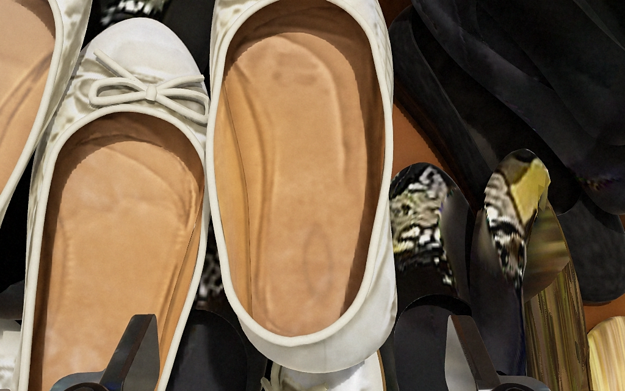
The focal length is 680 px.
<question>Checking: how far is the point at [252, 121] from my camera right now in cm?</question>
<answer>33.5 centimeters</answer>
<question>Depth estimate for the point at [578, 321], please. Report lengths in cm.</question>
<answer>42.0 centimeters</answer>
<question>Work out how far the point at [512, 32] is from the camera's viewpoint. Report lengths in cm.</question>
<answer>38.0 centimeters</answer>
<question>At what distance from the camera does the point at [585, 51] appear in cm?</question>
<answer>35.3 centimeters</answer>
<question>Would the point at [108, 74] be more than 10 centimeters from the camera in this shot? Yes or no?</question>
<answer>yes</answer>
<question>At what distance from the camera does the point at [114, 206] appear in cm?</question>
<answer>33.0 centimeters</answer>
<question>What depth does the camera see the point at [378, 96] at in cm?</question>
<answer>33.9 centimeters</answer>
